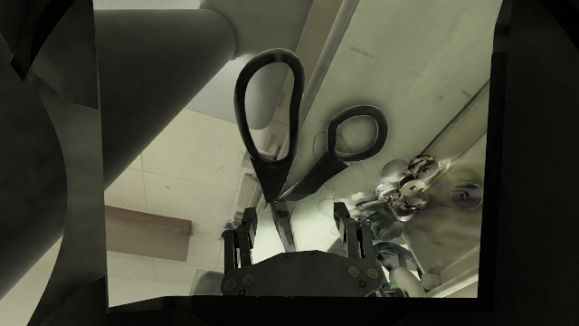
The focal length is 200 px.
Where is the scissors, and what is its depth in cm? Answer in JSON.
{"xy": [322, 168], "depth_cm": 16.4}
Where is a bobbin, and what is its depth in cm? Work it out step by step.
Location: (392, 196)
Endpoints: (378, 199), (397, 186)
Span in pixels = sqrt((397 - 378)^2 + (199 - 186)^2) = 23 px
Physical span: about 2.3 cm
Depth = focal length * physical span / span in pixels = 200 * 2.3 / 23 = 20.0 cm
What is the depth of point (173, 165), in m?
1.13
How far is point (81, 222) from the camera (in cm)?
1.3
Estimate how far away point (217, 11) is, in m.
0.51
